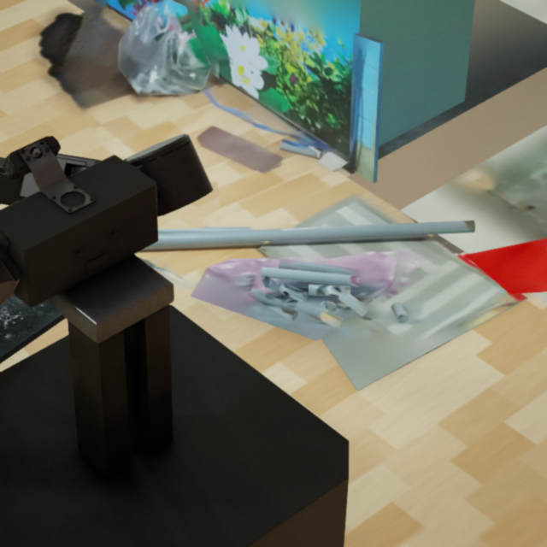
Checking: how far is the clear plastic bag @ (155, 60) from the long grey pipe @ (217, 236)?
67 cm
What's the depth to the flat mauve-brown strip @ (236, 150)?
393 cm
Compared to the point at (83, 448), how much farther from the lens is the clear plastic bag @ (155, 60)?
132 cm
How much farther from the viewer is the long grey pipe @ (217, 236) than the point at (265, 519)?
94 cm
Quick sanity check: the point at (267, 289) more than 640 cm out from the camera?
no
Depth estimate for the bright red container @ (527, 257), please.
366 cm
Between the point at (263, 52) and the point at (232, 420), which is further from where the shot was taken?
the point at (263, 52)
